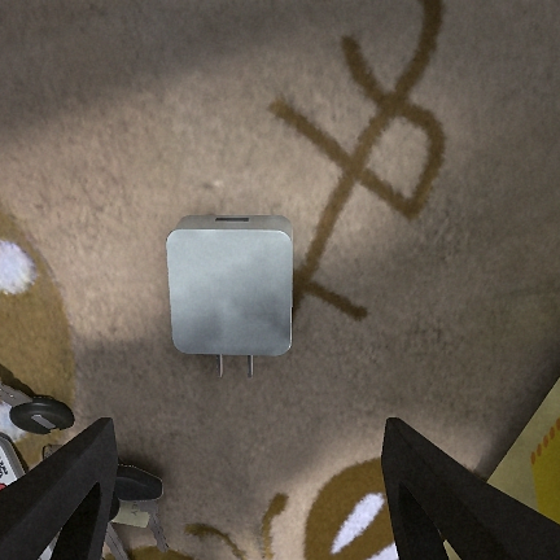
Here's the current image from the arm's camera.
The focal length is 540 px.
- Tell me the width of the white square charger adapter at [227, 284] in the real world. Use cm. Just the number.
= 4.5
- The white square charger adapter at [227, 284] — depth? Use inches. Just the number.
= 7.8
